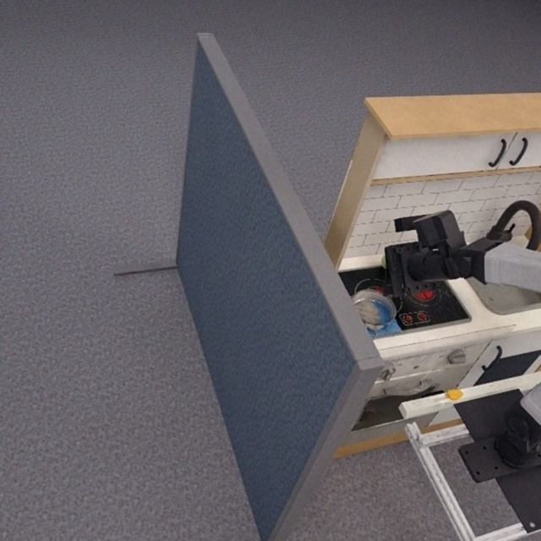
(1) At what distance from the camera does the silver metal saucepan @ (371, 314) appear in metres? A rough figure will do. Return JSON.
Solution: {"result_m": 1.3}
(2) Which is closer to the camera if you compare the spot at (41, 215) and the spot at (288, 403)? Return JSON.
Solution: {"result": "spot at (288, 403)"}
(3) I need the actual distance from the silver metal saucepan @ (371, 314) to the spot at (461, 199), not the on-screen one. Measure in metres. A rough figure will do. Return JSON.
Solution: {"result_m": 0.4}
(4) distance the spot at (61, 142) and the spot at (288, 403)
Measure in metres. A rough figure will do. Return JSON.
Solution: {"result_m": 1.8}
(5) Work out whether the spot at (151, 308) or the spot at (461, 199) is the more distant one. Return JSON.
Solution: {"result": "spot at (151, 308)"}
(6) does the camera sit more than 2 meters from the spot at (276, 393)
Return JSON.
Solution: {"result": false}
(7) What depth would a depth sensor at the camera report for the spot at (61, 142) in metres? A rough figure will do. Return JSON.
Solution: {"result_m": 2.5}
